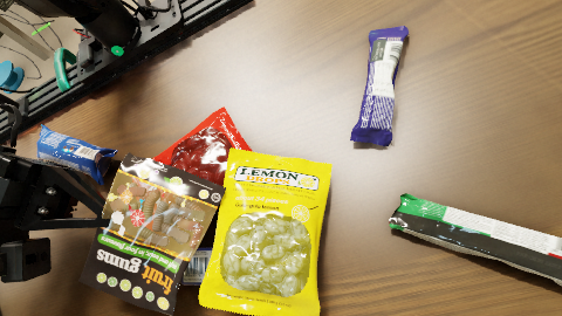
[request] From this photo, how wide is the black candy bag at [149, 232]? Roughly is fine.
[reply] roughly 4 in
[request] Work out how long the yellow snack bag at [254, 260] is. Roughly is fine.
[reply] roughly 6 in
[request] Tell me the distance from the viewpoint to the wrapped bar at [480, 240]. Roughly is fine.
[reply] roughly 9 in
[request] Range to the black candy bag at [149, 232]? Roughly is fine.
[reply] roughly 11 in
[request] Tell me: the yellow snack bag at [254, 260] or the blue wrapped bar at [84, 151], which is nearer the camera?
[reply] the yellow snack bag
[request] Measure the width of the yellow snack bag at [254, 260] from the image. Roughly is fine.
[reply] roughly 4 in
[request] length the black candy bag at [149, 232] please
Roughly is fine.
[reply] roughly 6 in
